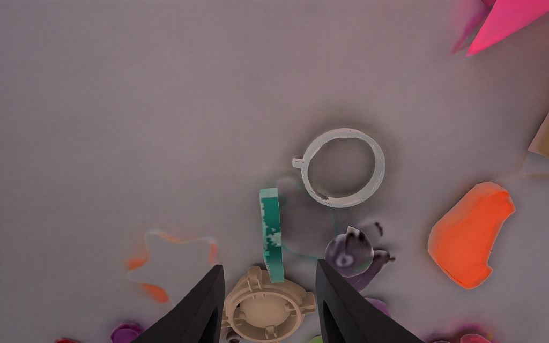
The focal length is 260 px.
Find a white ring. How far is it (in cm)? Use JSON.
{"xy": [378, 174], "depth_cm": 13.5}
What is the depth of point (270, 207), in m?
0.116
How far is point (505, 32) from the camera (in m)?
0.090
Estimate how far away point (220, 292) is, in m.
0.101
